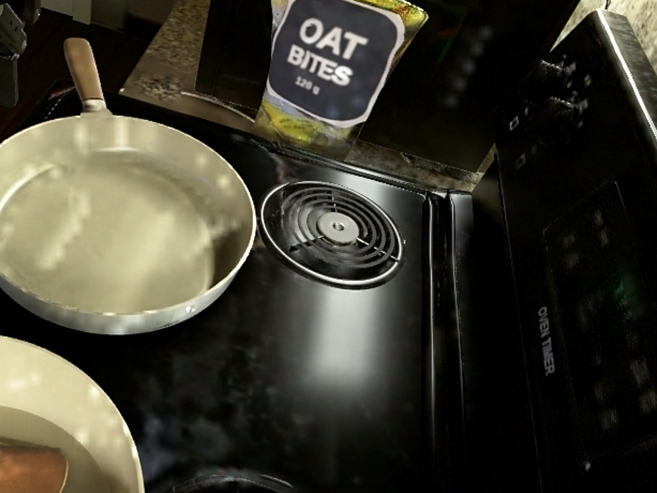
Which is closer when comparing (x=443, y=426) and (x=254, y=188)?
(x=443, y=426)

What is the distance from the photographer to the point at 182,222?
2.365ft

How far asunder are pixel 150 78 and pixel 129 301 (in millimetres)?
515

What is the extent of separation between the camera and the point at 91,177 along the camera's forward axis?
2.385ft

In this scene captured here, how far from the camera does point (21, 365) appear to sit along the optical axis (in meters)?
0.456

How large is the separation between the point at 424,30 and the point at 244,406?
57.7cm

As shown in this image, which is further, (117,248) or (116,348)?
(117,248)

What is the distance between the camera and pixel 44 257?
2.066 feet

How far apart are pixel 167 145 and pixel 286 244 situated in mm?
187

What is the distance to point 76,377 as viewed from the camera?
1.459ft

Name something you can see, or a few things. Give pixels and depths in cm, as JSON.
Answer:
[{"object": "burner knob", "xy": [554, 117], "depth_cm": 66.3}, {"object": "frying pan", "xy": [102, 180], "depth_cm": 72.8}]

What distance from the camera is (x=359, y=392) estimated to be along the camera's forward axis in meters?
0.650

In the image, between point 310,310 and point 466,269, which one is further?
point 466,269

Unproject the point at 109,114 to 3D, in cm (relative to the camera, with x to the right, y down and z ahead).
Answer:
(-24.9, -15.1, 72.1)

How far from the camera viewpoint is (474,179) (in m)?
1.075

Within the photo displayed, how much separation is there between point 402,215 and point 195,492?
454 millimetres

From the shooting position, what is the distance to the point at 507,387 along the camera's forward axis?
64.8 cm

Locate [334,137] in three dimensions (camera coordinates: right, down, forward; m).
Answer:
(0.008, -0.155, 0.940)
